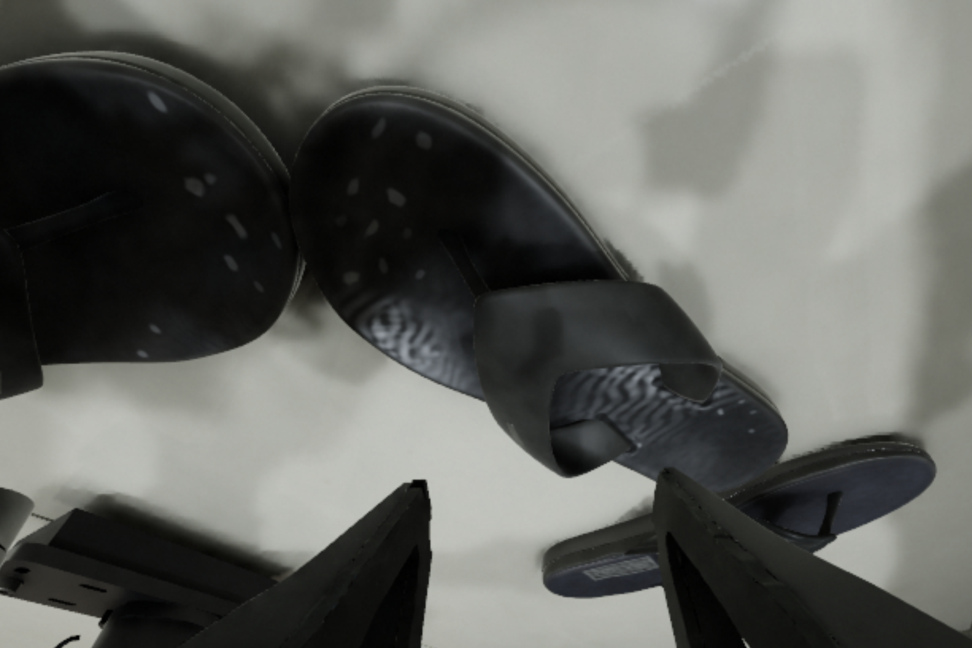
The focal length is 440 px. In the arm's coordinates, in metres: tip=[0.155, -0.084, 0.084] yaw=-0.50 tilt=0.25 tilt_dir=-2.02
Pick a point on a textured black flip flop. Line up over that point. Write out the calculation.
Textured black flip flop: pixel (412, 173)
Going straight down, the gripper lands at: (530, 334)
Gap right in the image ≈ -0.035 m
Gap up in the image ≈ 0.040 m
Image right, in the arm's axes = (cos(yaw), sin(yaw)) = (cos(-0.50), sin(-0.50)) = (0.878, -0.479)
Image up, in the arm's axes = (-sin(yaw), cos(yaw)) = (0.479, 0.878)
Move = gap right * image right + gap up * image up = -0.035 * (0.878, -0.479) + 0.040 * (0.479, 0.878) = (-0.012, 0.052) m
Target = tip + move = (0.155, -0.084) + (-0.012, 0.052) = (0.143, -0.032) m
Distance to move = sqrt((-0.012)^2 + 0.052^2) = 0.053 m
Lined up to begin with (within 0.02 m)? 0.053 >= 0.02, so no
